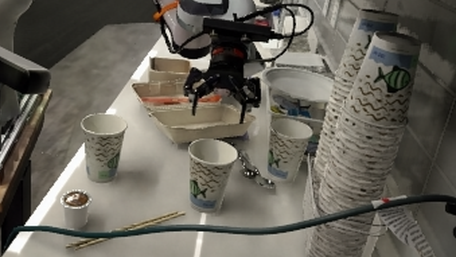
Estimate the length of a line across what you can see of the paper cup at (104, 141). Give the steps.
Actual span ≈ 13.6 cm
Opposite edges: (104, 113), (104, 182)
Apparent span = 182 − 113 = 69 px
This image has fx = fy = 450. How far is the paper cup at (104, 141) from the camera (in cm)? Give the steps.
Depth = focal length × actual span ÷ apparent span = 450 × 13.6 ÷ 69 = 88.7 cm
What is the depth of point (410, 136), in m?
0.750
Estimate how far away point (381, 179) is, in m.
0.654
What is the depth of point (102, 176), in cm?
87.2
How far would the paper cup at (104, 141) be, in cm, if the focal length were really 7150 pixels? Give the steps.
Depth = focal length × actual span ÷ apparent span = 7150 × 13.6 ÷ 69 = 1409.3 cm
